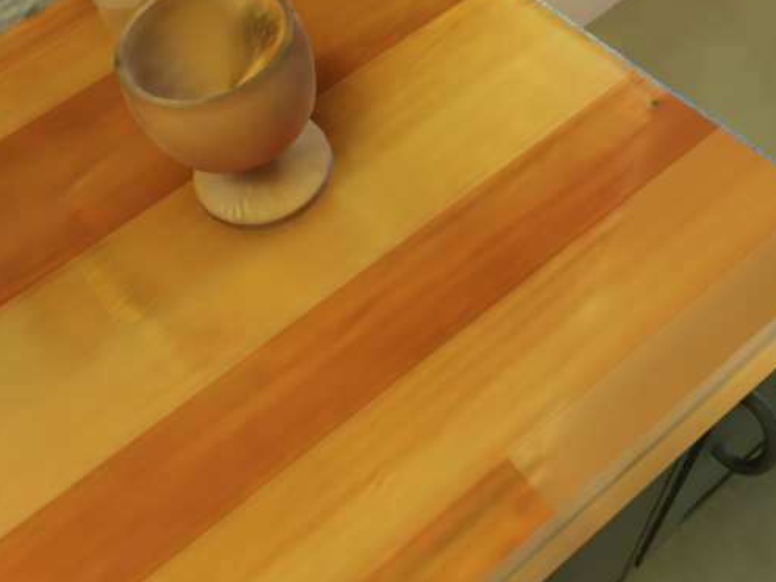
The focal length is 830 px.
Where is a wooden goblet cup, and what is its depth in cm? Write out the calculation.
Pixel: (255, 77)
Endpoints: (154, 142), (313, 62)
Span in pixels = √((313 − 154)² + (142 − 62)²) = 178 px
Real span ≈ 4.3 cm
Depth = focal length × real span ÷ span in pixels = 830 × 4.3 ÷ 178 = 20.1 cm
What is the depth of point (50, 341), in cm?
22.3
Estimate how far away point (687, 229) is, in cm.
21.3
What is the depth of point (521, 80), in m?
0.250
